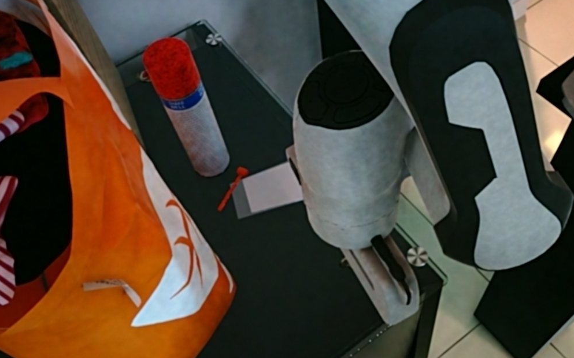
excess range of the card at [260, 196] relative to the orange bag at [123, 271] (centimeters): 30.5
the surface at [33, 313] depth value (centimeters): 34.3
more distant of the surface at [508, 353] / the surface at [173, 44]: surface at [508, 353]
